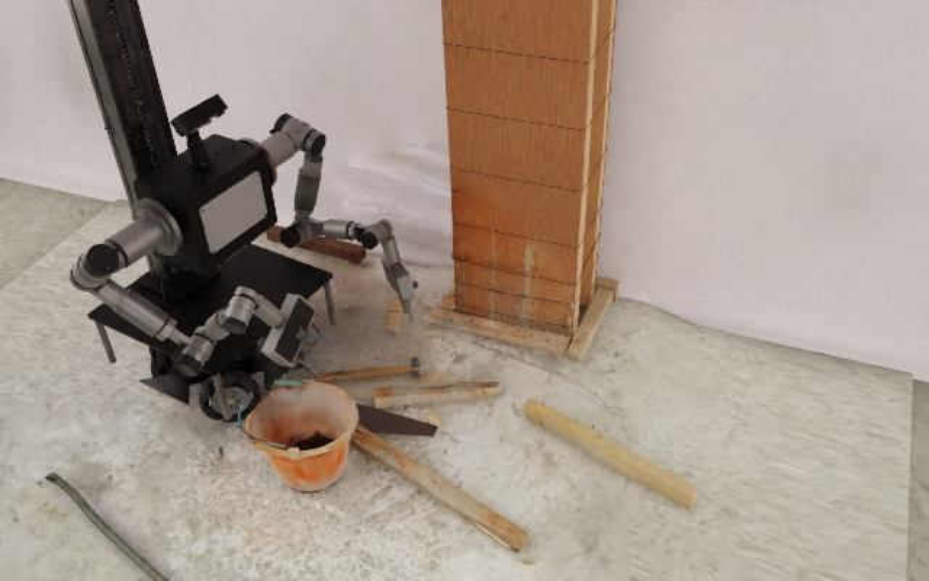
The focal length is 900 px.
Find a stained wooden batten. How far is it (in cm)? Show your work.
Pixel: (389, 394)
Edge pixels: (374, 398), (500, 389)
Apparent size = √((500 - 374)² + (398 - 389)²) = 126 px
Real size ≈ 37.5 cm
Depth = focal length · real size / apparent size = 900 · 37.5 / 126 = 267.9 cm
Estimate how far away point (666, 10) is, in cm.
247.9
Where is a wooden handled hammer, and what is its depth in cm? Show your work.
Pixel: (318, 378)
Edge pixels: (322, 372), (422, 367)
Apparent size = √((422 - 322)² + (372 - 367)²) = 100 px
Real size ≈ 30.8 cm
Depth = focal length · real size / apparent size = 900 · 30.8 / 100 = 277.2 cm
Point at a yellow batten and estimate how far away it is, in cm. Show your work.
Pixel: (608, 453)
Edge pixels: (526, 402), (696, 500)
Apparent size = √((696 - 526)² + (500 - 402)²) = 196 px
Real size ≈ 54.4 cm
Depth = focal length · real size / apparent size = 900 · 54.4 / 196 = 249.8 cm
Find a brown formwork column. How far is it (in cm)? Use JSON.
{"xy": [537, 122], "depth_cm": 244.1}
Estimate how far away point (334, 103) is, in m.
3.114
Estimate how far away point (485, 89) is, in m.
2.443
